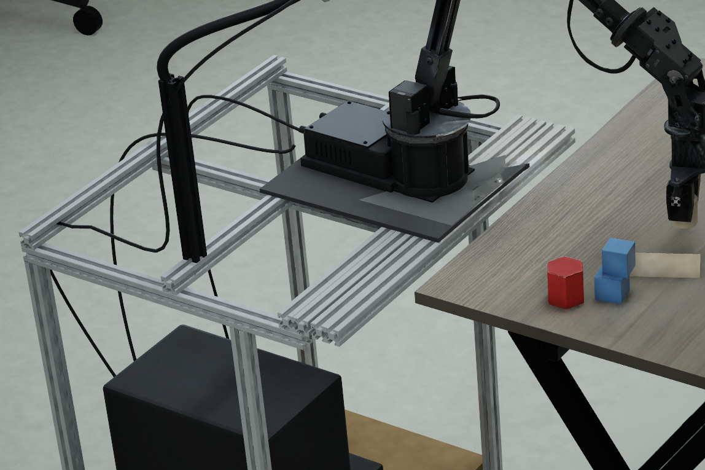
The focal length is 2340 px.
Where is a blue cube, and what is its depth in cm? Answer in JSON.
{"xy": [621, 260], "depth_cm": 244.9}
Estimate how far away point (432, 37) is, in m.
2.606
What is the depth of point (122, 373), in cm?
287.2
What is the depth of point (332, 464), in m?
2.869
